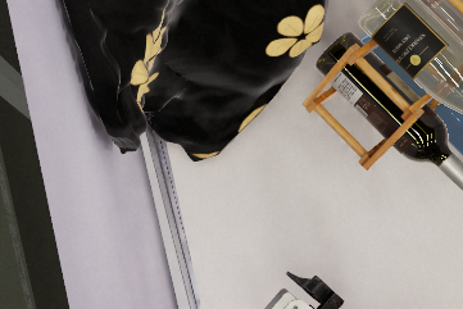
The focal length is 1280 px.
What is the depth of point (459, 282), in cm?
188.2
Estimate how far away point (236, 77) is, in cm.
179.8
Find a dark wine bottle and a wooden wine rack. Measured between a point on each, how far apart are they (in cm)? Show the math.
Dark wine bottle: at (422, 135), depth ~ 175.5 cm
Wooden wine rack: at (358, 53), depth ~ 173.9 cm
Gap in the image plane ~ 14.4 cm
Depth gap = 175.5 - 173.9 = 1.6 cm
Total distance = sqrt(gap in the image plane**2 + depth gap**2) = sqrt(14.4**2 + 1.6**2) = 14.5 cm
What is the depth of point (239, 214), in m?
1.94
